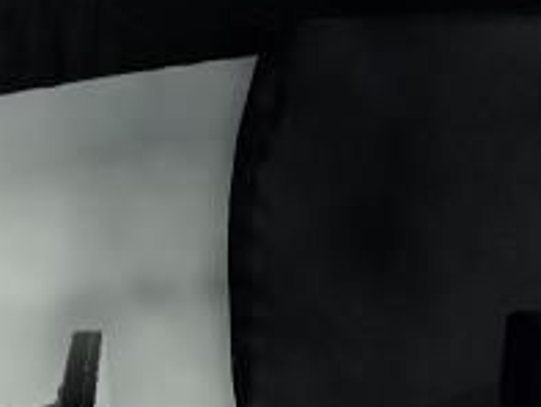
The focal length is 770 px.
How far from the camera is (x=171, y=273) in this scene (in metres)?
0.203

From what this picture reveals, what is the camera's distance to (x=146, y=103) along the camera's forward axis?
8.04 inches

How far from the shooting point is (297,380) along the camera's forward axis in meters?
0.204

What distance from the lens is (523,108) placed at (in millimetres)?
219

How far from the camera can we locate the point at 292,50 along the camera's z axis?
209 millimetres

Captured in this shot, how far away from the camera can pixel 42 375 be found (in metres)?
0.195

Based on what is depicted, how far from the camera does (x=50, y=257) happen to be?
0.197m

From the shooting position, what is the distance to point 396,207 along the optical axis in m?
0.211

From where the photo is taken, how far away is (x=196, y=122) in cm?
20.6
